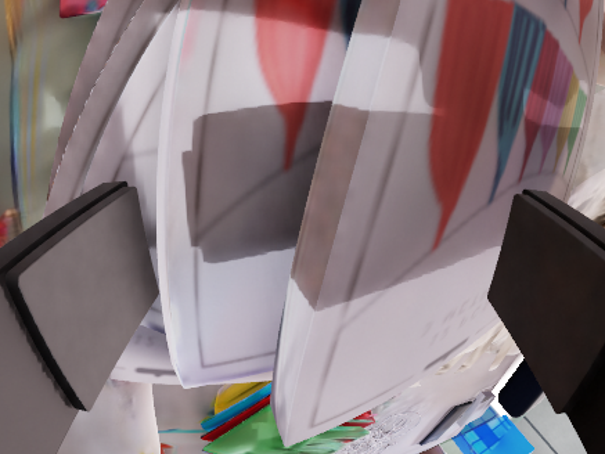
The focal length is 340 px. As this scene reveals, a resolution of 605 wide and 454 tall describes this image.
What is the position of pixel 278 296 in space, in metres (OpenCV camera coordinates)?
(-0.008, 0.025, 0.118)

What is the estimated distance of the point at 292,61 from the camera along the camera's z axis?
0.303ft

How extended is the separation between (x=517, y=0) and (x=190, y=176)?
0.382 ft

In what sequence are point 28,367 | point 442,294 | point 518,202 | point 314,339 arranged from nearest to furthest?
point 28,367, point 518,202, point 314,339, point 442,294

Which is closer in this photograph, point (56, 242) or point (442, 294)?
point (56, 242)

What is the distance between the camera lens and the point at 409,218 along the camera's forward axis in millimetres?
85

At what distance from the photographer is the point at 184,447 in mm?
352

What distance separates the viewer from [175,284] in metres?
0.101

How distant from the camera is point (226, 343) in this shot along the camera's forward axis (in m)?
0.116

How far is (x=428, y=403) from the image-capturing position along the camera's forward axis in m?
0.557

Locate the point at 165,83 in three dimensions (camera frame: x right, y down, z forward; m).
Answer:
(-0.042, -0.044, 0.093)

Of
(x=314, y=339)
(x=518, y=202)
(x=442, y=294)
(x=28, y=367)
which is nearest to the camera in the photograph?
(x=28, y=367)

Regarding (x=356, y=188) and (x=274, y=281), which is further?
(x=274, y=281)

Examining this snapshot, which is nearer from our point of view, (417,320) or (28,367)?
(28,367)

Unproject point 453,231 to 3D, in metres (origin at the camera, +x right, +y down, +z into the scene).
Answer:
(0.046, 0.001, 0.096)

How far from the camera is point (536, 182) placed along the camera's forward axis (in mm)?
116

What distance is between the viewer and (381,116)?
71 millimetres

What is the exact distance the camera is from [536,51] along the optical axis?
0.089 metres

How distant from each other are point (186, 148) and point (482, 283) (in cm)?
11.6

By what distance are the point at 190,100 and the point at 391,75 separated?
5.2 centimetres

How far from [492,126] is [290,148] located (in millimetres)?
62

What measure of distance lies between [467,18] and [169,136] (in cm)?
8.6

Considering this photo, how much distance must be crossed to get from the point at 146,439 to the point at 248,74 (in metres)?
0.280
